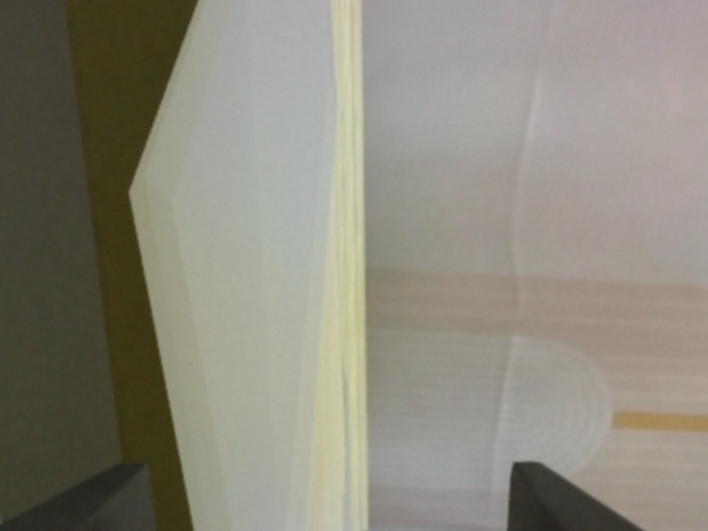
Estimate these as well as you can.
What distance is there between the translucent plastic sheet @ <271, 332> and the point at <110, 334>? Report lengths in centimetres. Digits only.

3.6

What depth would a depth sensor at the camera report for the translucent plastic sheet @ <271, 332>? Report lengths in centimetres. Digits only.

13.2

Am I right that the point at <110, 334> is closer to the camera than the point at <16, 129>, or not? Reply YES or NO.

YES

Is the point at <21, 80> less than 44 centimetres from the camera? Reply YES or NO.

YES

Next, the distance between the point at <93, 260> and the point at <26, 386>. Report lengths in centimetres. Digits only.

3.2

